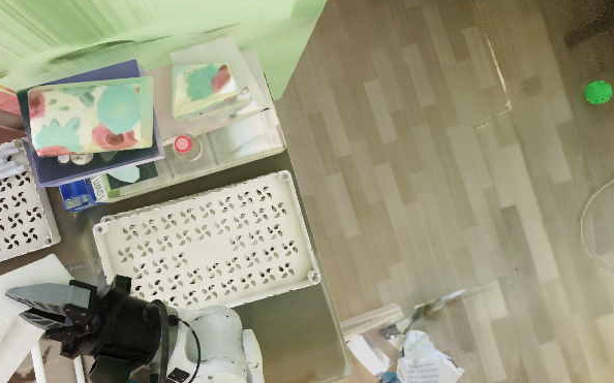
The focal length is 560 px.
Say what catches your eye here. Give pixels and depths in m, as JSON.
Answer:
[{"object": "crumpled paper", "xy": [416, 366], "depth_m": 1.768}, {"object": "small floral box", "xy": [202, 86], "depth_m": 0.787}]

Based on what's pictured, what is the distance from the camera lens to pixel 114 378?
59.0cm

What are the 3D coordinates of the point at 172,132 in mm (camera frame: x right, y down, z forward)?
(-209, -91, 845)

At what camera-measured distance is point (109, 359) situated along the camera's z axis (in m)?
0.601

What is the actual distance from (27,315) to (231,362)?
23.7 cm

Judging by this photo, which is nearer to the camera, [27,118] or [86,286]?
[86,286]

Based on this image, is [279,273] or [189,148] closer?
[189,148]

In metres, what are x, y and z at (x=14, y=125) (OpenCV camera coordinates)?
(-0.537, -0.121, 0.982)

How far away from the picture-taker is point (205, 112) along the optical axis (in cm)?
83.0

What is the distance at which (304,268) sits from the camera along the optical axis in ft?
3.357

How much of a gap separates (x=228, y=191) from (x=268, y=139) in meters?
0.129

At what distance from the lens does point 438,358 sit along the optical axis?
1.802 m

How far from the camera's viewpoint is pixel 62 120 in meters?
0.708

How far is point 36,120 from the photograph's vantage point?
704 mm

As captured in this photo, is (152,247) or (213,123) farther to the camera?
(152,247)

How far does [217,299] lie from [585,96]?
59.03 inches

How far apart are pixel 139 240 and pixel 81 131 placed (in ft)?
1.047

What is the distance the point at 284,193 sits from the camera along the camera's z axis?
1.018 m
